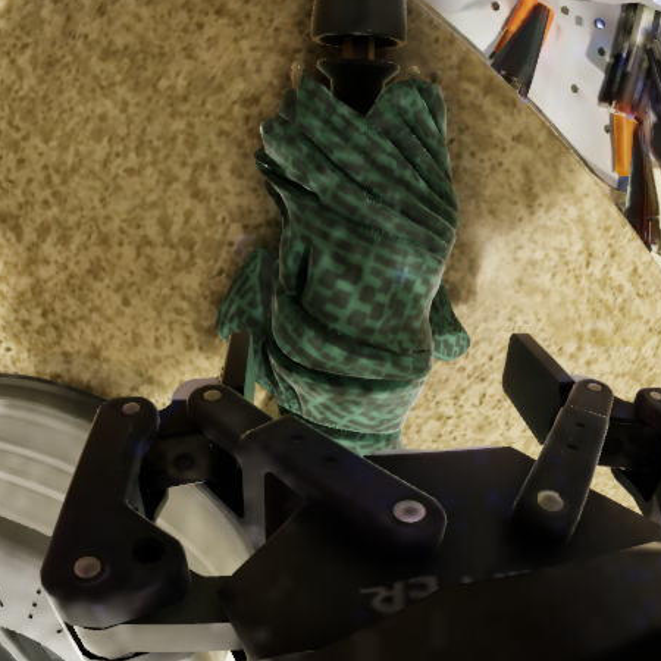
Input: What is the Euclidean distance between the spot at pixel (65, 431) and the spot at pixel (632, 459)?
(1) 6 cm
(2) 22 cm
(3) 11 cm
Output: (2) 22 cm
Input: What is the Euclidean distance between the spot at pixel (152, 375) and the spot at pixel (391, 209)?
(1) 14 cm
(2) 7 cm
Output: (1) 14 cm
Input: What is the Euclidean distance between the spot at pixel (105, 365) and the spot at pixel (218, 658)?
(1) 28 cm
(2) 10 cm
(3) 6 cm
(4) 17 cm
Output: (4) 17 cm
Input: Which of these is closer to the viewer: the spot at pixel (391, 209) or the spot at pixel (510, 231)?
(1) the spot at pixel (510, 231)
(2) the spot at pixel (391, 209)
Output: (2) the spot at pixel (391, 209)
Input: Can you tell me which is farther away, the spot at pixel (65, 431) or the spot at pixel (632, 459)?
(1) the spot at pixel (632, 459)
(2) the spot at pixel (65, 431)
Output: (2) the spot at pixel (65, 431)
